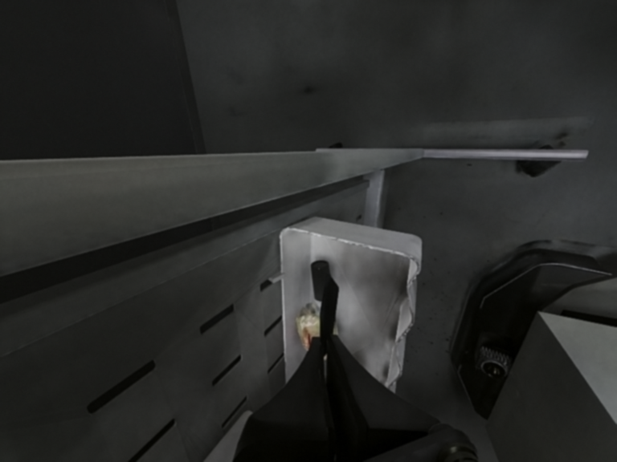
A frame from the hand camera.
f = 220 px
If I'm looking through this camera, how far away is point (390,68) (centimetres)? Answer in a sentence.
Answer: The camera is separated from point (390,68) by 58.9 cm.
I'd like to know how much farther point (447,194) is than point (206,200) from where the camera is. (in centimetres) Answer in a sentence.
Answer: The additional distance from the camera to point (447,194), beyond point (206,200), is 53.5 cm.
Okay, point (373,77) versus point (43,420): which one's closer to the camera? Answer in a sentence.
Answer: In the depth comparison of point (373,77) and point (43,420), the closer one is point (43,420).
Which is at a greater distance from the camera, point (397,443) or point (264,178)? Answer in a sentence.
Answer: Between point (397,443) and point (264,178), the one lying at greater depth is point (264,178).
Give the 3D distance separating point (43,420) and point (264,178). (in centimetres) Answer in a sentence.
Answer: Measured in 3D, the distance from point (43,420) to point (264,178) is 10.6 cm.
